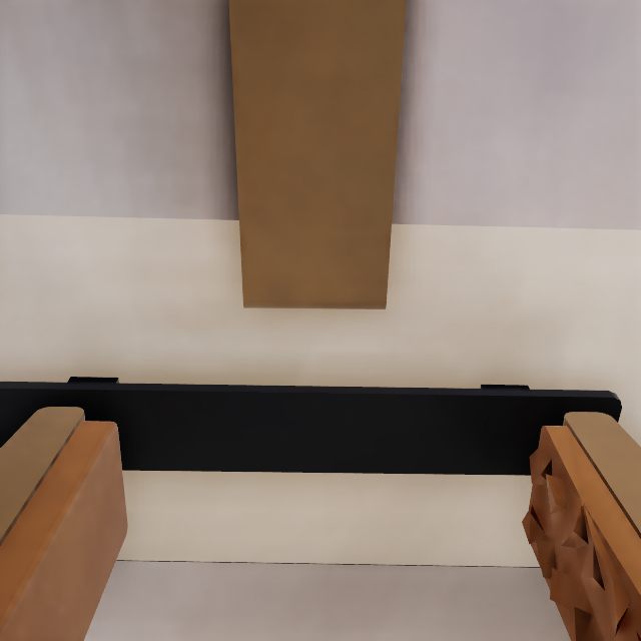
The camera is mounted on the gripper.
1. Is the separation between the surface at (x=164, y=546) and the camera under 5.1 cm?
no
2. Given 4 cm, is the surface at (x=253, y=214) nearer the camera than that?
no
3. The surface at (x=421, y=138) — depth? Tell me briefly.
In camera coordinates, the surface at (x=421, y=138) has a depth of 6.7 cm.
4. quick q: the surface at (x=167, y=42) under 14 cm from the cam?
yes
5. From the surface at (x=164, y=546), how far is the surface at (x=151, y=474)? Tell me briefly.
The surface at (x=164, y=546) and the surface at (x=151, y=474) sit about 1.1 cm from each other.
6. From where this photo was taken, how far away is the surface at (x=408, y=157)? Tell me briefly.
The distance between the lens and the surface at (x=408, y=157) is 6.8 cm.
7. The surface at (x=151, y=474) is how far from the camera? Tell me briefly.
The camera sees the surface at (x=151, y=474) at a depth of 8.2 cm.
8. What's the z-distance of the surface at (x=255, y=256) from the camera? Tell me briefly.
The surface at (x=255, y=256) appears at a camera distance of 6.3 cm.
